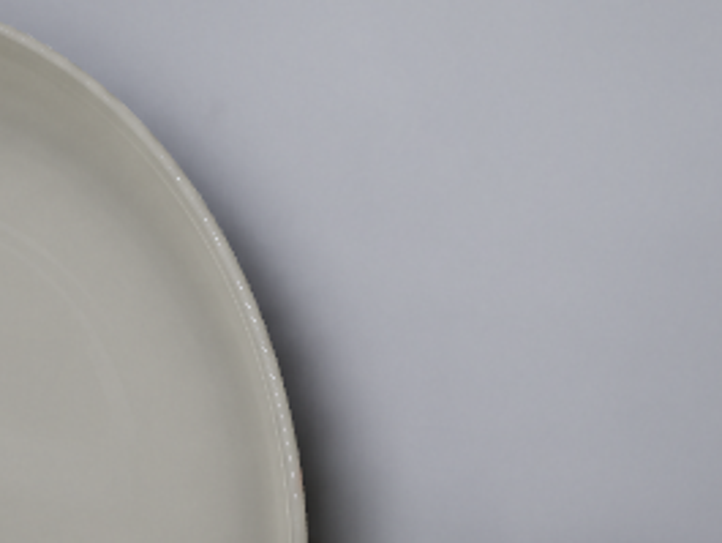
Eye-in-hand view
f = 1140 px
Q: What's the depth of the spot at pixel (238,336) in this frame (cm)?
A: 18.1 cm
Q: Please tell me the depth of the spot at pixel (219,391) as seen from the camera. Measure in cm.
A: 19.1 cm
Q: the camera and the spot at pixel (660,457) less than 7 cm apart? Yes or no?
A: No
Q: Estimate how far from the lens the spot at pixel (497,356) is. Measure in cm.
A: 18.8 cm
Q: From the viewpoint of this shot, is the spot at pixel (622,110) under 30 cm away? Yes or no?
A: Yes
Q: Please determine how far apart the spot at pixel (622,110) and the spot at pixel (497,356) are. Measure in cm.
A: 4.3 cm
